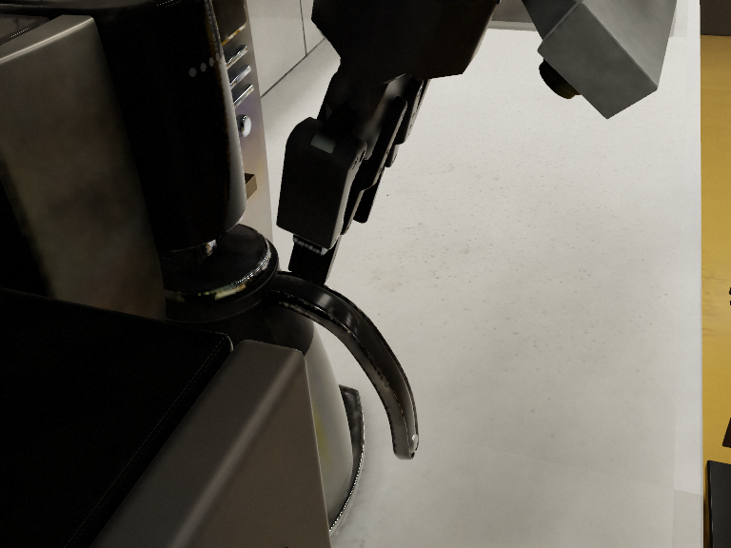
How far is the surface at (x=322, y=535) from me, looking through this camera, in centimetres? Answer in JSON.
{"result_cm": 23.1}
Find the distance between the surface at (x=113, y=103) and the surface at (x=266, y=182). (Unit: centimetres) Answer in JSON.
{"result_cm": 19.2}
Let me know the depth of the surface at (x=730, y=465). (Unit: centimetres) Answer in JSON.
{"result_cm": 150.7}
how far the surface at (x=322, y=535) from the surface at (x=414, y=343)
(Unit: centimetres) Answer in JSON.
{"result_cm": 45.9}
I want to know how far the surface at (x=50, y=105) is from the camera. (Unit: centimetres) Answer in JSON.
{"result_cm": 31.6}
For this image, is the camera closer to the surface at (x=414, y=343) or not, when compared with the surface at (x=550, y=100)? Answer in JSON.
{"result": true}
